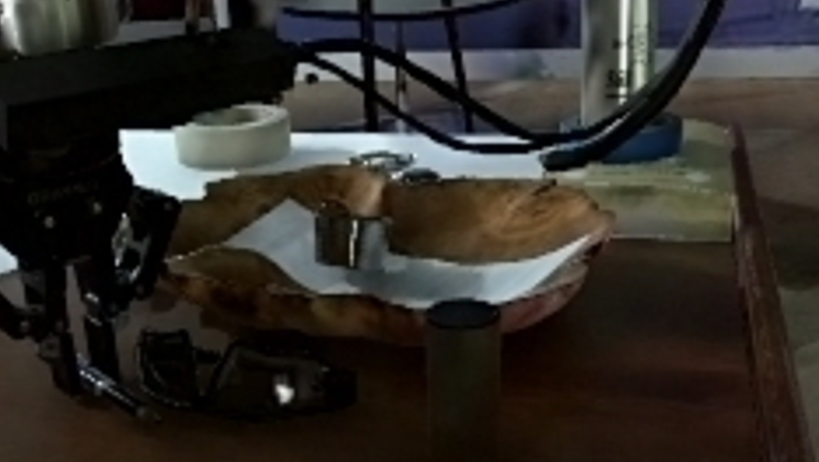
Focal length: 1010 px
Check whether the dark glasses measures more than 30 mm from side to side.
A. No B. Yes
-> B
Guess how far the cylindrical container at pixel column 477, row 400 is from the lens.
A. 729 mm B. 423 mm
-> B
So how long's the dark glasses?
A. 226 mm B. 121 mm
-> B
